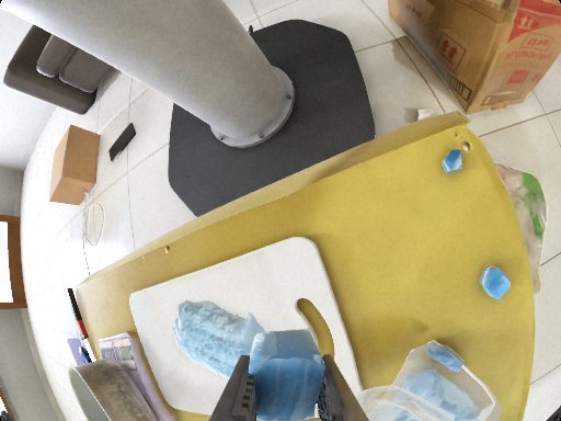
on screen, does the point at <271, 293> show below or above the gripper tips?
above
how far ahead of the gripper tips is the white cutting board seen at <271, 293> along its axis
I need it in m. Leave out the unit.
0.138
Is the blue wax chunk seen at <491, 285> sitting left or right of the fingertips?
right
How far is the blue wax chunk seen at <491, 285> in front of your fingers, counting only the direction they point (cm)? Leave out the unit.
5.3
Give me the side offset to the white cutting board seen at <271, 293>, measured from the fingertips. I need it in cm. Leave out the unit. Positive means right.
-1.1
